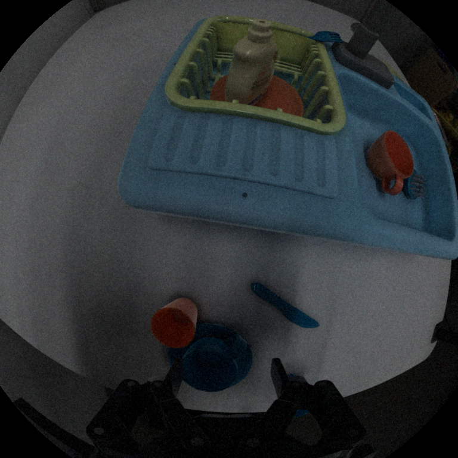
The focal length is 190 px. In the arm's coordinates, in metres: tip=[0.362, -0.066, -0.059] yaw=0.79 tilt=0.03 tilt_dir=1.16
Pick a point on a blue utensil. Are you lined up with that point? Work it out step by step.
Blue utensil: pixel (305, 322)
Going straight down, the gripper lands at: (226, 349)
Error right in the image ≈ 0.095 m
Error up in the image ≈ 0.014 m
Image right, in the arm's axes = (cos(yaw), sin(yaw)) = (cos(0.79), sin(0.79)) = (0.704, 0.710)
Image up, in the arm's axes = (-sin(yaw), cos(yaw)) = (-0.710, 0.704)
Move = error right × image right + error up × image up = 0.095 × (0.704, 0.710) + 0.014 × (-0.710, 0.704) = (0.057, 0.077) m
Target = tip + move = (0.362, -0.066) + (0.057, 0.077) = (0.419, 0.011) m
Distance to move = √(0.057² + 0.077²) = 0.096 m
Lined up (within 0.02 m)? 0.096 ≥ 0.02, so no
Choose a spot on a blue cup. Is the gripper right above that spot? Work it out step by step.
Blue cup: pixel (207, 358)
Going straight down, the gripper lands at: (226, 349)
Error right in the image ≈ -0.023 m
Error up in the image ≈ -0.025 m
Image right, in the arm's axes = (cos(yaw), sin(yaw)) = (cos(0.79), sin(0.79)) = (0.704, 0.710)
Image up, in the arm's axes = (-sin(yaw), cos(yaw)) = (-0.710, 0.704)
Move = error right × image right + error up × image up = -0.023 × (0.704, 0.710) + (-0.025) × (-0.710, 0.704) = (0.002, -0.034) m
Target = tip + move = (0.362, -0.066) + (0.002, -0.034) = (0.364, -0.100) m
Distance to move = √(0.002² + (-0.034)²) = 0.034 m
Lined up (within 0.02 m)? 0.034 ≥ 0.02, so no
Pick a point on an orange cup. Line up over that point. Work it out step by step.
Orange cup: pixel (176, 325)
Going straight down, the gripper lands at: (226, 349)
Error right in the image ≈ -0.054 m
Error up in the image ≈ 0.021 m
Image right, in the arm's axes = (cos(yaw), sin(yaw)) = (cos(0.79), sin(0.79)) = (0.704, 0.710)
Image up, in the arm's axes = (-sin(yaw), cos(yaw)) = (-0.710, 0.704)
Move = error right × image right + error up × image up = -0.054 × (0.704, 0.710) + 0.021 × (-0.710, 0.704) = (-0.053, -0.024) m
Target = tip + move = (0.362, -0.066) + (-0.053, -0.024) = (0.309, -0.090) m
Distance to move = √((-0.053)² + (-0.024)²) = 0.058 m
Lined up before the move (within 0.02 m)? 0.058 ≥ 0.02, so no
